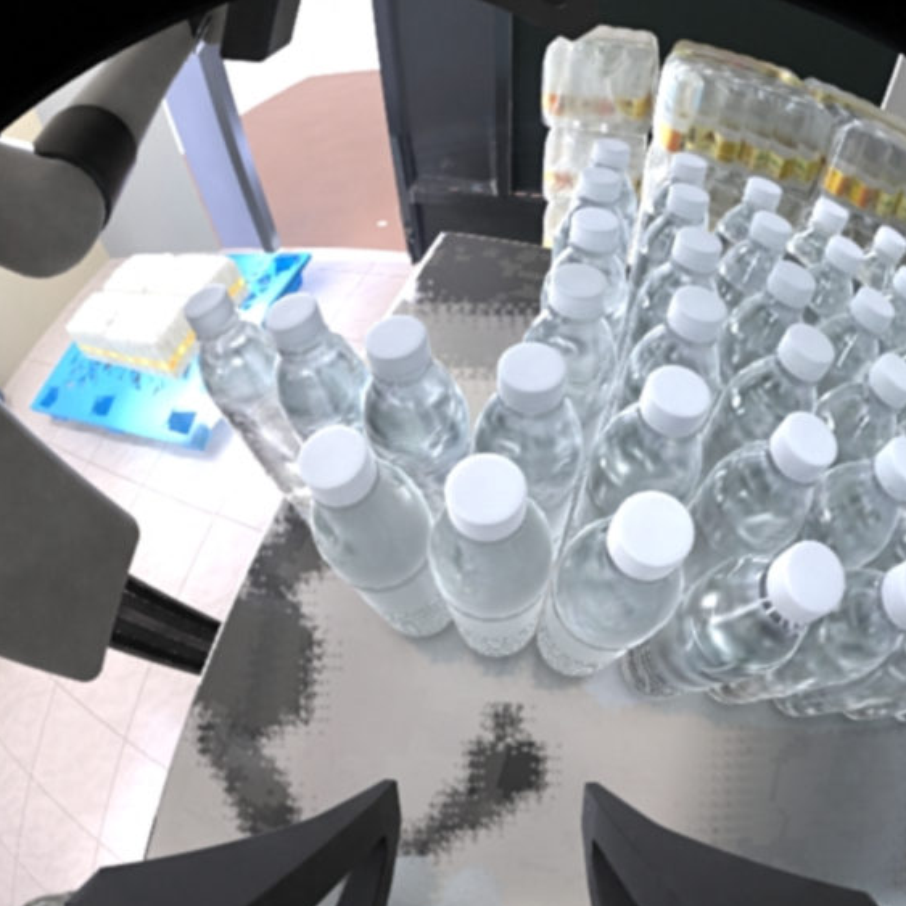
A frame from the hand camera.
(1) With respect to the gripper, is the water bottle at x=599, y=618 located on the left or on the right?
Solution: Right.
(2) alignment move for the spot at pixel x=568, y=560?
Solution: 1.1 inches to the right, 1.5 inches up.
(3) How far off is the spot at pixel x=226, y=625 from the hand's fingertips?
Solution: 13.2 inches.
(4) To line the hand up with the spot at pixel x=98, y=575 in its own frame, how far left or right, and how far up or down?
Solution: 13.6 inches to the left, 0.7 inches down.
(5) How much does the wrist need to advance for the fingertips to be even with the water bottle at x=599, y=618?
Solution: 3.5 inches.
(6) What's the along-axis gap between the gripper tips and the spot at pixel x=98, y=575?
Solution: 8.4 inches.
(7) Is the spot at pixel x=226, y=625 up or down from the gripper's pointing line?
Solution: Down.
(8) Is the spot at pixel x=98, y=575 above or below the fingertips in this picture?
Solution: Above.
